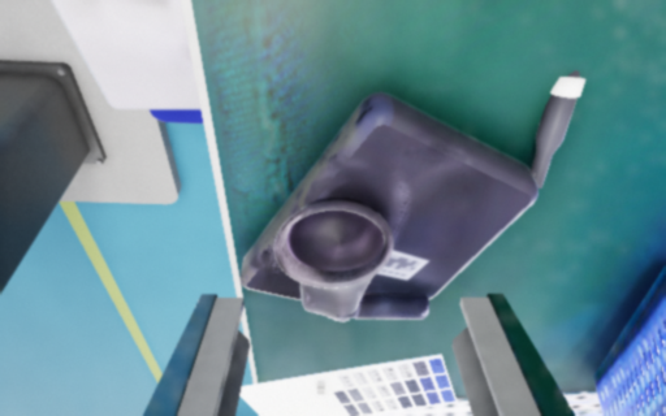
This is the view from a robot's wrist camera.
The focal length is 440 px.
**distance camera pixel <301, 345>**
29.6 centimeters

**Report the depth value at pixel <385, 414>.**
37.6 centimeters

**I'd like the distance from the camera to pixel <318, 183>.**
17.0 centimeters

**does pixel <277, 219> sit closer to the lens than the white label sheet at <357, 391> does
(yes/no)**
Yes

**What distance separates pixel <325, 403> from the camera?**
35.8 centimeters

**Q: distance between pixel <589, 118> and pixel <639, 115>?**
1.8 centimeters

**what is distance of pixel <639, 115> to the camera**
17.0 centimeters

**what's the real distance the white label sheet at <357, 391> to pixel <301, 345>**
8.1 centimeters

